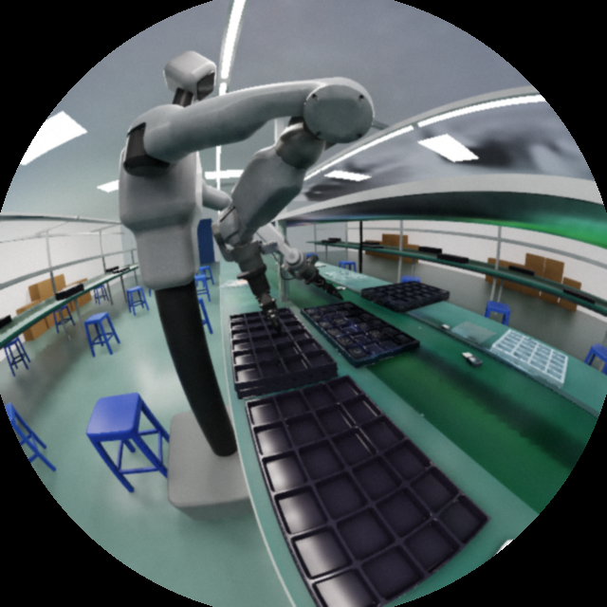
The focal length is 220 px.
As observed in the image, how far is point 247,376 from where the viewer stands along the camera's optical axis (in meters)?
0.491

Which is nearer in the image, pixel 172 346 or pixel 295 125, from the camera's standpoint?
pixel 295 125

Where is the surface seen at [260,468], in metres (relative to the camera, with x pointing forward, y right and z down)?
(0.281, -0.071, 0.269)

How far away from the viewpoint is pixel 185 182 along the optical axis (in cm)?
37.2

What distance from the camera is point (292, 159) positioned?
0.895 ft

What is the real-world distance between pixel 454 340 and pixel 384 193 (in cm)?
59.3

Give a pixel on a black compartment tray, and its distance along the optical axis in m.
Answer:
[369,345], 0.645 m

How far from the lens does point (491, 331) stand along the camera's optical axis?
2.130 feet

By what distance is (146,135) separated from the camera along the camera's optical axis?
0.211 m

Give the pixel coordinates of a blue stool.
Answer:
[121, 426]

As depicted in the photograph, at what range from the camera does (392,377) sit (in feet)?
1.651

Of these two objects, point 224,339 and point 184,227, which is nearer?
point 184,227

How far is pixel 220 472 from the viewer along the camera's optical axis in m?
0.643

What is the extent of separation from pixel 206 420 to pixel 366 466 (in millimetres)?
602

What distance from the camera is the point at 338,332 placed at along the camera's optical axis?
0.715 metres

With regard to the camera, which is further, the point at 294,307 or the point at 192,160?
the point at 294,307

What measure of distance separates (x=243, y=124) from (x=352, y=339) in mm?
622

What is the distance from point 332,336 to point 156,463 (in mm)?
979

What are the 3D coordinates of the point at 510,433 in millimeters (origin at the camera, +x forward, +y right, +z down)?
(243, 427, 268)
